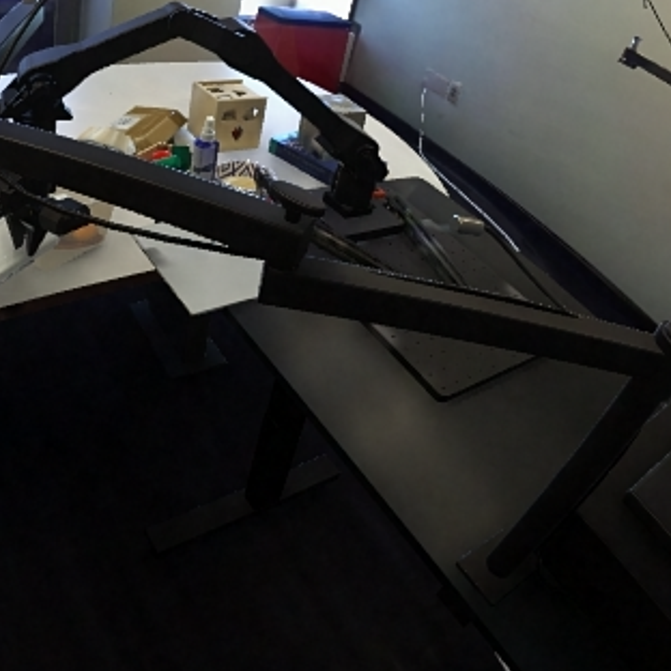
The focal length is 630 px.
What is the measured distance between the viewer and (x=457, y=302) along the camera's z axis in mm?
375

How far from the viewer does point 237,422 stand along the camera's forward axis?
6.035 ft

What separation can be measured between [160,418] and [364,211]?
1041 mm

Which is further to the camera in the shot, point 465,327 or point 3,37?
point 3,37

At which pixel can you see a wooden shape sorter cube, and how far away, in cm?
(246, 102), 143.5 cm

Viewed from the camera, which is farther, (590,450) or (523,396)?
(523,396)

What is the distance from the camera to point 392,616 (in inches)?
58.37

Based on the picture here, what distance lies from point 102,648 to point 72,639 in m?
0.073

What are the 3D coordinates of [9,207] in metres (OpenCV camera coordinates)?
(-0.388, -0.162, 0.679)

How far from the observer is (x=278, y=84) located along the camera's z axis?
804 mm

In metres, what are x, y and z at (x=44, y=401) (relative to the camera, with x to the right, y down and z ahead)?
(-0.856, 0.185, 1.707)

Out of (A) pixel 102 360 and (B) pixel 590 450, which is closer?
(B) pixel 590 450

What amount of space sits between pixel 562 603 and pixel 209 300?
1.849 feet

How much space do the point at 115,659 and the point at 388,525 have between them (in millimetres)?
821

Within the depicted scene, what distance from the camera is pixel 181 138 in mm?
1479

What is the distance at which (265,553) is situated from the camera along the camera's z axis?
153.2cm

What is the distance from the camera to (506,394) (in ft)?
2.694

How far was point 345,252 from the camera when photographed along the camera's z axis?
0.929 m
